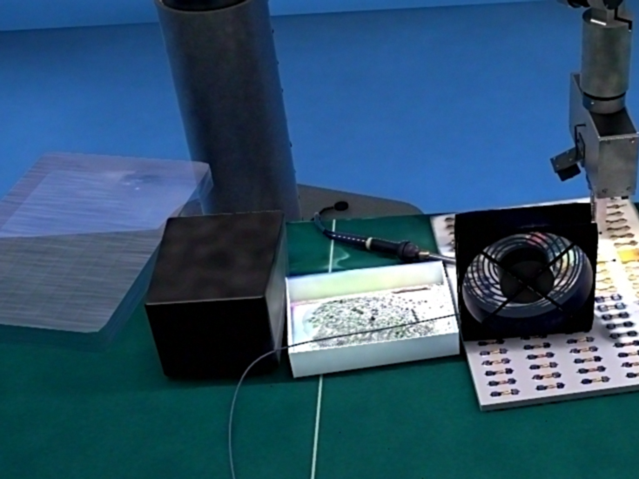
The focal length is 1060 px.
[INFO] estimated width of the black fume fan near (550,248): 140 mm
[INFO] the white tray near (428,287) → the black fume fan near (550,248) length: 175 mm
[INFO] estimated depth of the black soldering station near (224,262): 1081 mm
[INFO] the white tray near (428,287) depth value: 1188 mm
